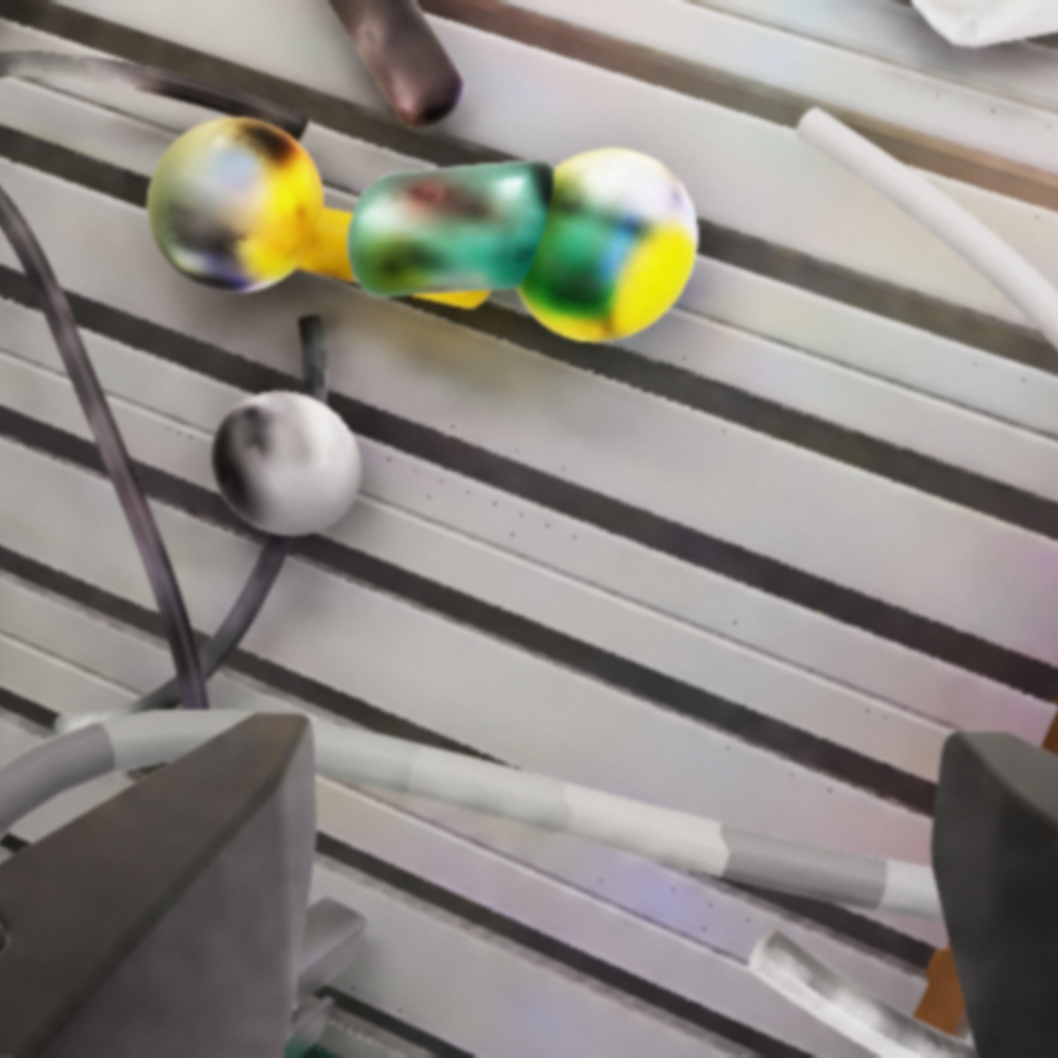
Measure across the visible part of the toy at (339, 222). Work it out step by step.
Actual span: about 10.9 cm
Edge pixels: (147, 206), (695, 252)
Span in pixels = sqrt((695 - 147)^2 + (252 - 206)^2) = 550 px
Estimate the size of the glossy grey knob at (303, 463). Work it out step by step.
Actual span: about 3.0 cm
Edge pixels: (212, 463), (361, 463)
Span in pixels = 361 - 212 = 149 px
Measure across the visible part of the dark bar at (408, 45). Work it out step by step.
Actual span: about 1.6 cm
Edge pixels: (369, 70), (433, 30)
Span in pixels = sqrt((433 - 369)^2 + (70 - 30)^2) = 75 px
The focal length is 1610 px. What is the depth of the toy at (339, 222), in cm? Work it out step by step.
Depth = focal length * actual span / span in pixels = 1610 * 10.9 / 550 = 31.9 cm
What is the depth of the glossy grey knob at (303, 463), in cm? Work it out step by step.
Depth = focal length * actual span / span in pixels = 1610 * 3.0 / 149 = 32.4 cm
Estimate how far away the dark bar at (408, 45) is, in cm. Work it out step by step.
Depth = focal length * actual span / span in pixels = 1610 * 1.6 / 75 = 34.3 cm
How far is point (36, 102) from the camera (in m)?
0.367
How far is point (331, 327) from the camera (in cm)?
34.9
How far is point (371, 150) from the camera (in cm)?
34.7
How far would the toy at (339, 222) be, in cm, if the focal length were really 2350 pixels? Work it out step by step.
Depth = focal length * actual span / span in pixels = 2350 * 10.9 / 550 = 46.6 cm
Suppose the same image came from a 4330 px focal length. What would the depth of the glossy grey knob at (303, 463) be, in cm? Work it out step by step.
Depth = focal length * actual span / span in pixels = 4330 * 3.0 / 149 = 87.2 cm
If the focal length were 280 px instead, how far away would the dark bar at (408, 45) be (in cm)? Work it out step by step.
Depth = focal length * actual span / span in pixels = 280 * 1.6 / 75 = 6.0 cm
